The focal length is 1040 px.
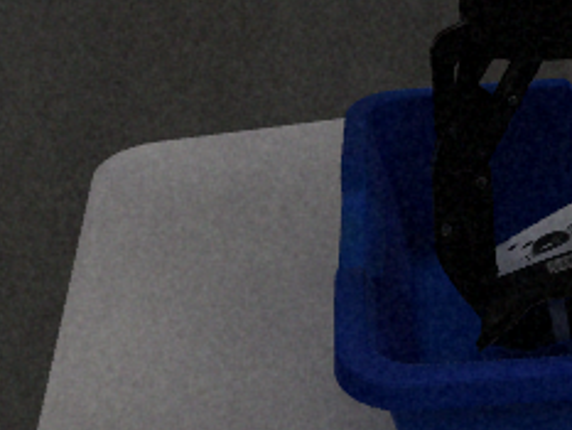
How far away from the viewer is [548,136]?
52.8 cm

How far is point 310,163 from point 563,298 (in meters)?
0.29

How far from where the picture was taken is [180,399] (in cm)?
47.0

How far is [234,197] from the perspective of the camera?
0.62 meters

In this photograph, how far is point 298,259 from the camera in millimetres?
557

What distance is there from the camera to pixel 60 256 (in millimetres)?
2102

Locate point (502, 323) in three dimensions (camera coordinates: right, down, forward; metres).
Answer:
(0.083, 0.041, 0.395)

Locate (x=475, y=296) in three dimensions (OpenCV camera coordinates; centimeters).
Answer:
(7.9, 3.4, 43.3)

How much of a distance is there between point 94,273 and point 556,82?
0.26 m

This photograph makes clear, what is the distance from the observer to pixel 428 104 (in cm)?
52.6

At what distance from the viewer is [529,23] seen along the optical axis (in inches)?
15.23

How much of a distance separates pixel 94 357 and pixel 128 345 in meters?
0.02

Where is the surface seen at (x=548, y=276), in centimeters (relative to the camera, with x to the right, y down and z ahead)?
(10.4, 2.4, 40.5)

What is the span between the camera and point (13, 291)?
79.37 inches

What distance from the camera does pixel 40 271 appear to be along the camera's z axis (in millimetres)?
2064
